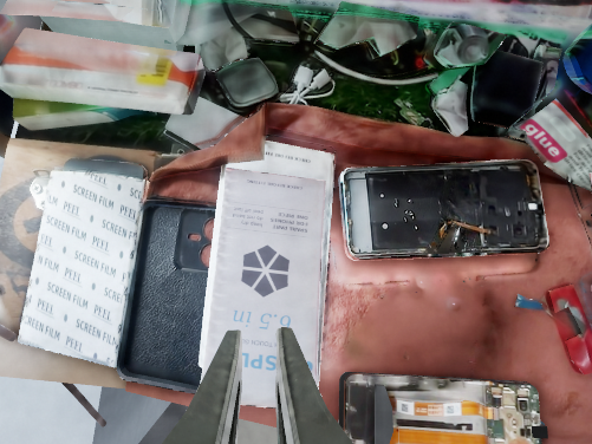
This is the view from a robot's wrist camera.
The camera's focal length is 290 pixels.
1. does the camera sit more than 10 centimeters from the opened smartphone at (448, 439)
Yep
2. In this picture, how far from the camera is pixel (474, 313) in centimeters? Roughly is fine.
26 centimeters
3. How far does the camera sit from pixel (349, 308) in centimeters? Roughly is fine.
25 centimeters
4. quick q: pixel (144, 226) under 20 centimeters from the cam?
Nope
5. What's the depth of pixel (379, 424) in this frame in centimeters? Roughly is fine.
23 centimeters
